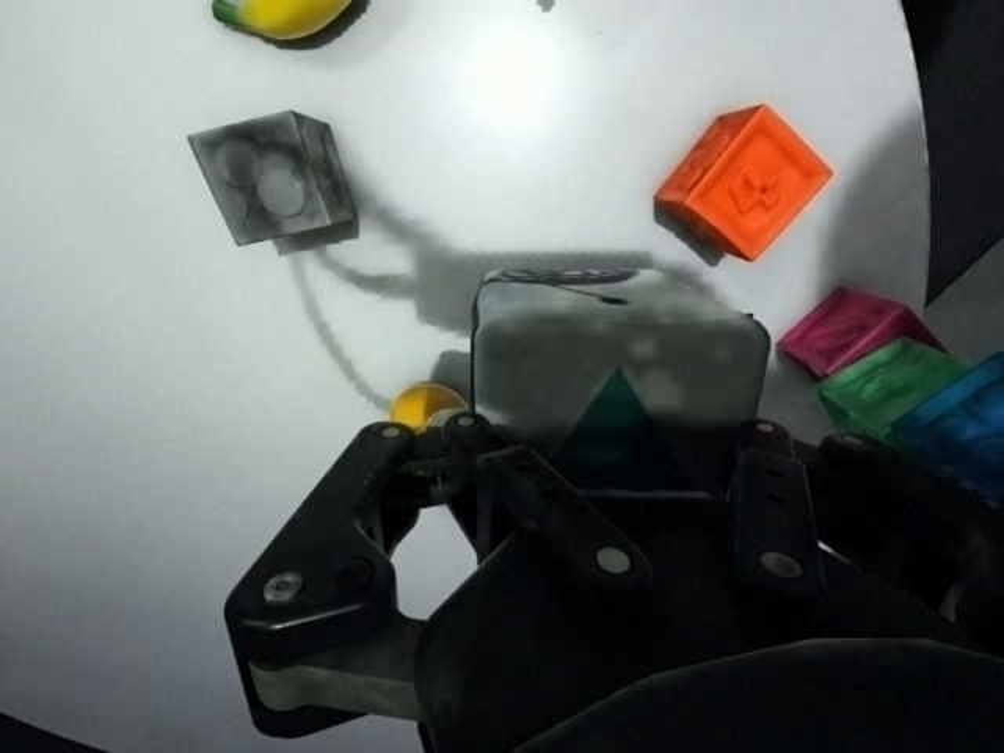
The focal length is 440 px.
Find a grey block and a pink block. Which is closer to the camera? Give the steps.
Grey block: at (273, 184), depth ≈ 22.6 cm
Pink block: at (835, 333), depth ≈ 28.4 cm
Depths: 22.6 < 28.4
Answer: grey block
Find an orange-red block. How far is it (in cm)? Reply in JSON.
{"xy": [771, 181], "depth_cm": 22.8}
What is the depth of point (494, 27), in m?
0.244
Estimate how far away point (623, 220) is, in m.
0.285
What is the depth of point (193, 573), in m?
0.409
